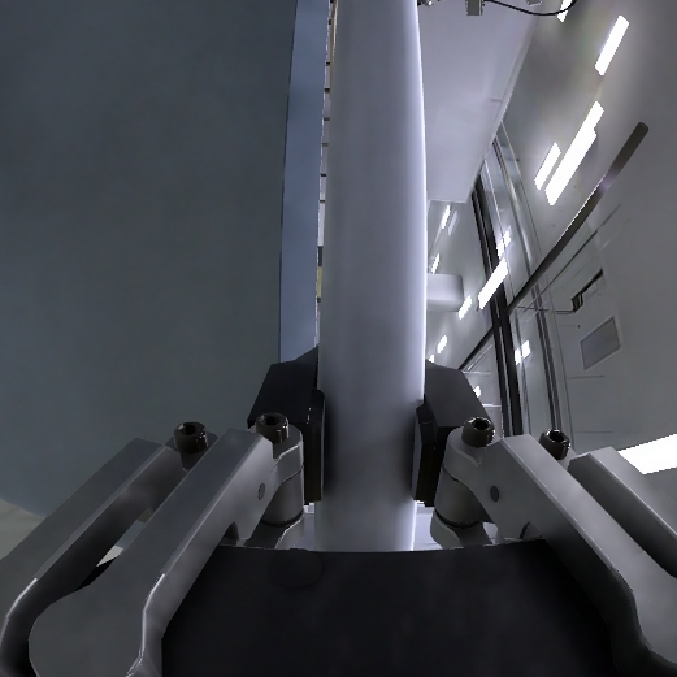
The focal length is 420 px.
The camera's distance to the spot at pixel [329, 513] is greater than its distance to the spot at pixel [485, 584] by 4.4 cm.
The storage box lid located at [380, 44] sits 8.4 cm from the camera.
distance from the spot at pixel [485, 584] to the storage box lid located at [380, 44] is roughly 10.9 cm
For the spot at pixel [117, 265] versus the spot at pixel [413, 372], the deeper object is the spot at pixel [117, 265].
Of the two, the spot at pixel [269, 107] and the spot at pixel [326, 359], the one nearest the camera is the spot at pixel [326, 359].
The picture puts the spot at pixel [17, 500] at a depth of 22.8 cm.
